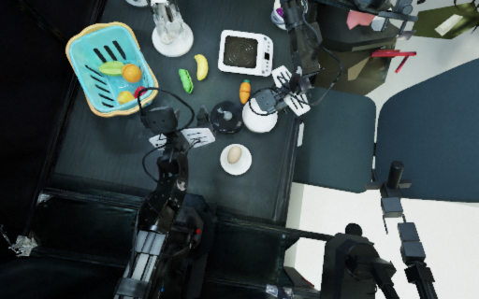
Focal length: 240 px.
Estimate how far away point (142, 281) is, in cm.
34.4
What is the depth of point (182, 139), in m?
0.51
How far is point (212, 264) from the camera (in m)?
0.71
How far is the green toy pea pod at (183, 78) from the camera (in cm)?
80.0
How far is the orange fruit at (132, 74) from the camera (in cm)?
77.3
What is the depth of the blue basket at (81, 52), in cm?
64.9
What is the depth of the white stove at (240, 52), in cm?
82.0
